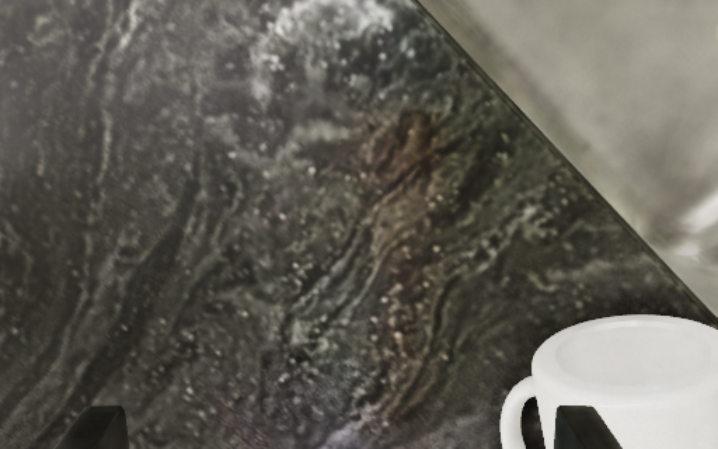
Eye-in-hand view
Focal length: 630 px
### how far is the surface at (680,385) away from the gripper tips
12.0 cm

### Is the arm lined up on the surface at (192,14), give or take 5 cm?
Nope

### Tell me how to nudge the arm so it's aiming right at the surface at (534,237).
7.6 cm to the right, 0.6 cm up

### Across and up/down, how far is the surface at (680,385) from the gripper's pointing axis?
10.5 cm to the right, 2.2 cm down

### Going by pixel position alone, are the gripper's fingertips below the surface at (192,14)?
Yep

